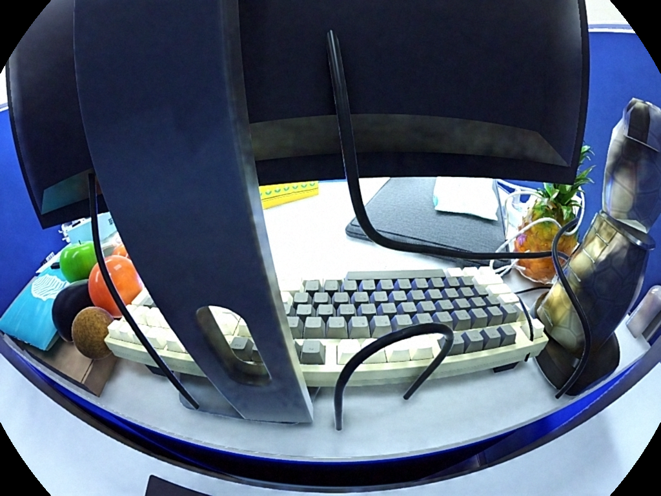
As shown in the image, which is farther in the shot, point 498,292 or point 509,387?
point 498,292

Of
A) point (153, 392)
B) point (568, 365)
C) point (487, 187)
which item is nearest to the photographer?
point (568, 365)

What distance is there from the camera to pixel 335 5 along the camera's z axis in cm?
8.6

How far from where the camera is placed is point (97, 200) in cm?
16.6

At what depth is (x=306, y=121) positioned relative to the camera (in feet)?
0.406

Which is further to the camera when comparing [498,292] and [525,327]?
[498,292]

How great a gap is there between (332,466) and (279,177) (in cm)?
27.9

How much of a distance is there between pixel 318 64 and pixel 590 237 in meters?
0.263

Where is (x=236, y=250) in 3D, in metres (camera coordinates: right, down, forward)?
(-0.031, 0.001, 0.080)

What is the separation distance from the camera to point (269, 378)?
134mm

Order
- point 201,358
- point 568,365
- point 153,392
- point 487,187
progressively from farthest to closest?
point 487,187 > point 153,392 > point 568,365 > point 201,358

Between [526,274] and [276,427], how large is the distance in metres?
0.370

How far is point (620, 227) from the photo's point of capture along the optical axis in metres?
0.117

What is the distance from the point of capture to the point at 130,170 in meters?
0.062

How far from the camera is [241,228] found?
7.6 cm

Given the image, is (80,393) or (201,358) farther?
(80,393)

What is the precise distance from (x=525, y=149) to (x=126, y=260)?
0.413 metres

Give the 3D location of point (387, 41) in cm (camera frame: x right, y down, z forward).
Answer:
(2.8, -10.3, 9.7)

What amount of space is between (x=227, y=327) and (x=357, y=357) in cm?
13.0

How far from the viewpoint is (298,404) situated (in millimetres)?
151

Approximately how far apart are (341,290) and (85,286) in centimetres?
32.9

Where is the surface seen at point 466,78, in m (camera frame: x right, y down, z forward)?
(0.074, -0.093, 0.106)

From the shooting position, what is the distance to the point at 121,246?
0.971ft
